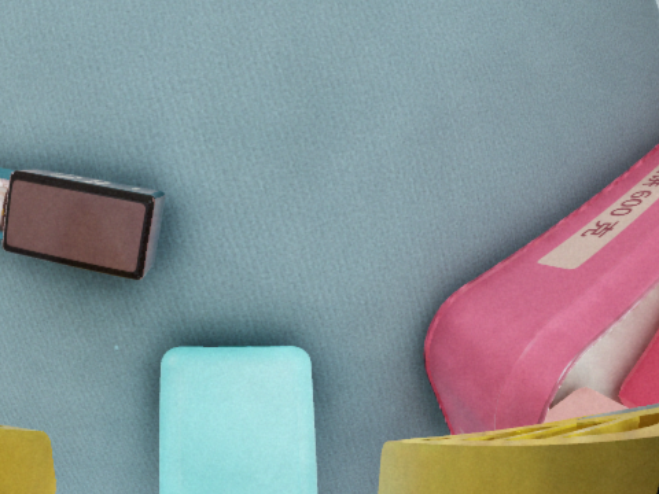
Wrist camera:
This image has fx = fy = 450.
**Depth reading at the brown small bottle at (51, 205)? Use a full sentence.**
The brown small bottle at (51, 205) is at a depth of 8.6 cm.

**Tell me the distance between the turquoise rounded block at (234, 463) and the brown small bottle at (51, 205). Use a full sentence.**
The actual distance between the turquoise rounded block at (234, 463) and the brown small bottle at (51, 205) is close to 7.4 cm.

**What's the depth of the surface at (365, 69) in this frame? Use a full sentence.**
The range from the camera to the surface at (365, 69) is 11.7 cm.

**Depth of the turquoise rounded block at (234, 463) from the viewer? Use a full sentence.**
Seen from the camera, the turquoise rounded block at (234, 463) lies at a depth of 9.8 cm.

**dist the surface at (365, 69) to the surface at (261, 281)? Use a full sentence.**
The distance from the surface at (365, 69) to the surface at (261, 281) is 6.5 cm.

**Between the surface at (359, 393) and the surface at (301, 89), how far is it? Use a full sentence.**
The distance separating the surface at (301, 89) and the surface at (359, 393) is roughly 9.0 cm.

